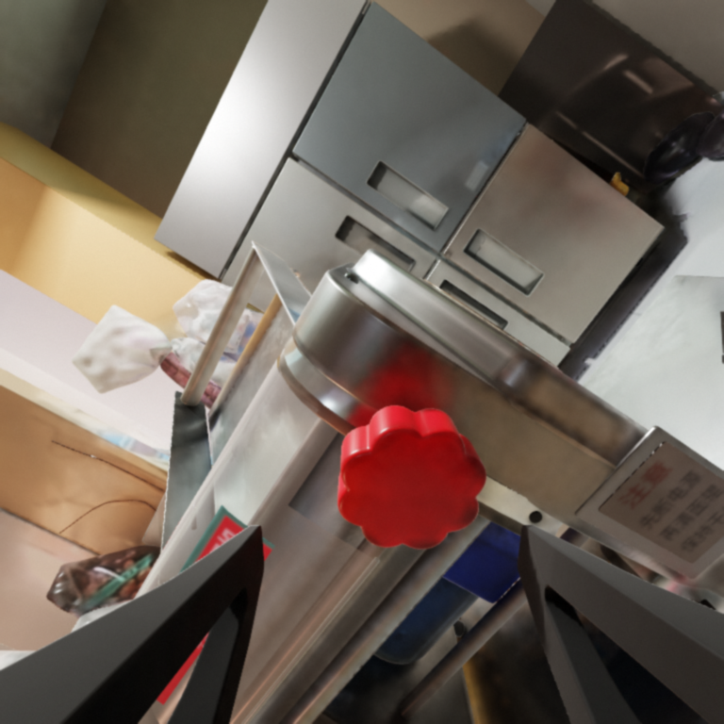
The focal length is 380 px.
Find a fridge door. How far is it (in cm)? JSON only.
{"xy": [560, 232], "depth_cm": 157.2}
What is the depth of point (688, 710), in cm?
26.2
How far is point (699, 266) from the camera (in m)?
1.50
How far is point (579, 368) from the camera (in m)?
1.81
